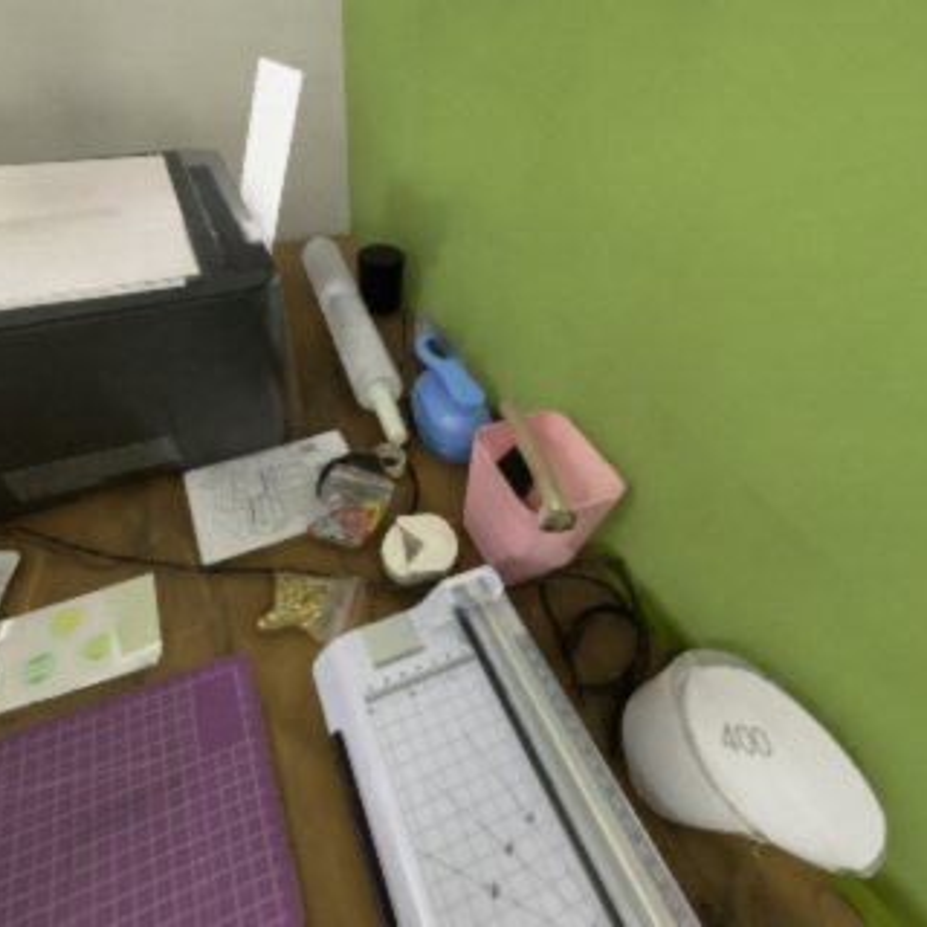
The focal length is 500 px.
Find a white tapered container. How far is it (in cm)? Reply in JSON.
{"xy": [711, 774], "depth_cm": 22.6}
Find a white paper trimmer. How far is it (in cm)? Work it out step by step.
Position in the image: (488, 795)
Edges: (365, 870), (590, 739)
Apparent span = sqrt((590 - 365)^2 + (870 - 739)^2) = 260 px
Actual span ≈ 13.4 cm
Depth = focal length * actual span / apparent span = 500 * 13.4 / 260 = 25.8 cm
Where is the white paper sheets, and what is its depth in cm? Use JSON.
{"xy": [13, 207], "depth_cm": 45.2}
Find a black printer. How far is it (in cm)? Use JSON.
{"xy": [50, 421], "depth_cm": 38.5}
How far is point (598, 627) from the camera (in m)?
0.383
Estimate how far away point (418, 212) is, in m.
0.589
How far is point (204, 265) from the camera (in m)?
0.400
